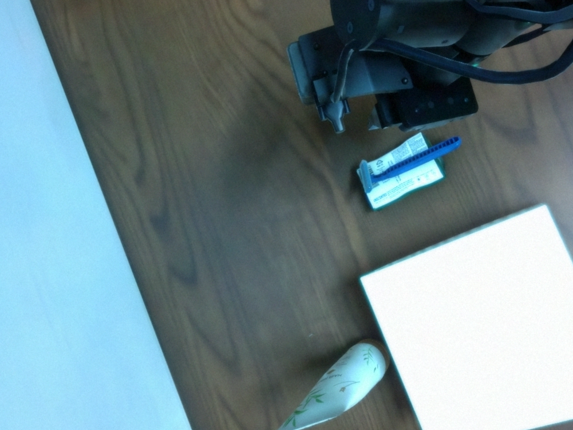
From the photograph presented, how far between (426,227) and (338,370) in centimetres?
19.4

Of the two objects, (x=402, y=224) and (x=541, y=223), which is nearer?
(x=541, y=223)

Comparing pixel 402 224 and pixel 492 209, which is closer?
pixel 492 209

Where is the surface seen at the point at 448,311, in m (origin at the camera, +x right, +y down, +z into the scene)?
(0.157, 0.094, 0.479)

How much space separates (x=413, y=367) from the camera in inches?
19.50

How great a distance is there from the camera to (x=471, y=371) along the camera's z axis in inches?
18.54

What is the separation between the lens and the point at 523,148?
53.0 centimetres

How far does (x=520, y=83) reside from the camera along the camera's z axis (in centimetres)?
21.6

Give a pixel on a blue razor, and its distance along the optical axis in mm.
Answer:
[456,140], 528 mm

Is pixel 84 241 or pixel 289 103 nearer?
pixel 289 103

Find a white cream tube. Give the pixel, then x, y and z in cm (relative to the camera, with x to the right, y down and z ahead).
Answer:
(335,388), at (4.6, 16.2, 46.5)

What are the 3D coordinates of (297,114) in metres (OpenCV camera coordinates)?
(0.015, -0.127, 0.642)

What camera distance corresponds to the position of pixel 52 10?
2.677 feet

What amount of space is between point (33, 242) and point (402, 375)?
47.5 centimetres

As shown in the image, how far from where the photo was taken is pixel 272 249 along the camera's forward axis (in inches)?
26.13

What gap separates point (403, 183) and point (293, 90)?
7.59 inches

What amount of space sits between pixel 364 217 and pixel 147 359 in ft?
1.21

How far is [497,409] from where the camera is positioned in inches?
18.18

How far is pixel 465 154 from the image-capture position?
556 mm
